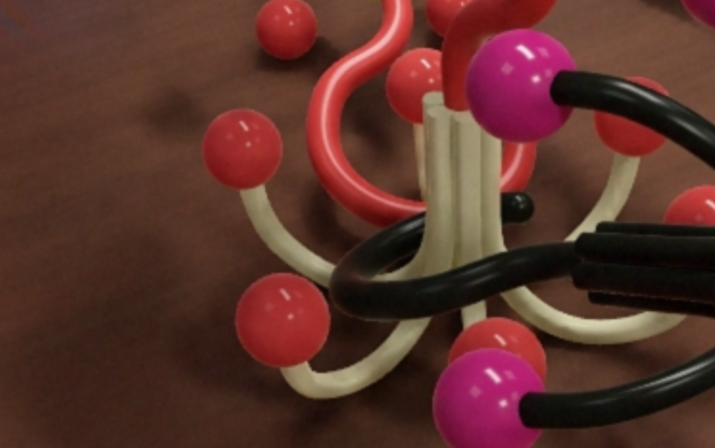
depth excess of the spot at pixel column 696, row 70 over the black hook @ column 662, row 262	6.6 in
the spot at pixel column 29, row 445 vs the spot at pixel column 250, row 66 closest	the spot at pixel column 29, row 445
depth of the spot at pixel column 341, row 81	15.3 in
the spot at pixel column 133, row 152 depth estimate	16.7 in
